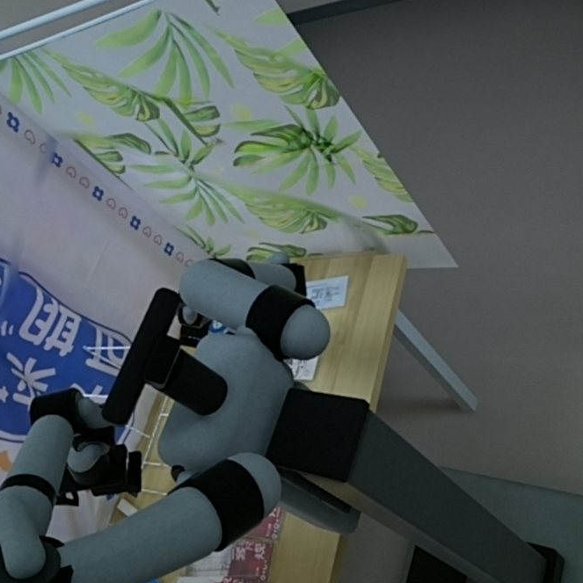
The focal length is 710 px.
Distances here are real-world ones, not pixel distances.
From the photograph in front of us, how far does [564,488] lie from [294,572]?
2.961 ft

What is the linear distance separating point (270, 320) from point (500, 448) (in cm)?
131.6

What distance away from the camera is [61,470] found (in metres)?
0.84

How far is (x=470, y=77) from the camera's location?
2883mm

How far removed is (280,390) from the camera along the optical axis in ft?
3.32

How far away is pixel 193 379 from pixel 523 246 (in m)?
1.74

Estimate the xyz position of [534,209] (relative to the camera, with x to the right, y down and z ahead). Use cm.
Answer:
(83.0, -28.0, 240.4)

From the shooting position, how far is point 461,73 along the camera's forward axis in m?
2.92

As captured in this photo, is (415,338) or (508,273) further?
(508,273)

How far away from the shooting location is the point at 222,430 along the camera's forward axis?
92.8 cm

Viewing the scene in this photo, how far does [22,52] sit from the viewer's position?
133.8 centimetres

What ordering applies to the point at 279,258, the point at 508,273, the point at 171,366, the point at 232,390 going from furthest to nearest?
the point at 508,273 → the point at 279,258 → the point at 232,390 → the point at 171,366

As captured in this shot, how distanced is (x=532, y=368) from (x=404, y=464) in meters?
1.24

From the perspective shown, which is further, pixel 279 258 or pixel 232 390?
pixel 279 258

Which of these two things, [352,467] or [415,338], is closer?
[352,467]

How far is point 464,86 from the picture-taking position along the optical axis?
9.430 ft

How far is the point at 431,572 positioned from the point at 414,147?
5.521 ft

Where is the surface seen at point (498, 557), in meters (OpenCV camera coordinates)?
(0.390, 0.503, 1.339)

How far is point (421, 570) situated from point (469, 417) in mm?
526

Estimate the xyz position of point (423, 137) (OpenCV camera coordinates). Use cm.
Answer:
(53.6, -62.5, 285.4)

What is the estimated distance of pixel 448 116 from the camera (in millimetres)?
2837

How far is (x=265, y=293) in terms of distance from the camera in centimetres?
101.1

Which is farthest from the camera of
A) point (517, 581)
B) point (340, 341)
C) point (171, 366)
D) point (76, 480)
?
point (340, 341)
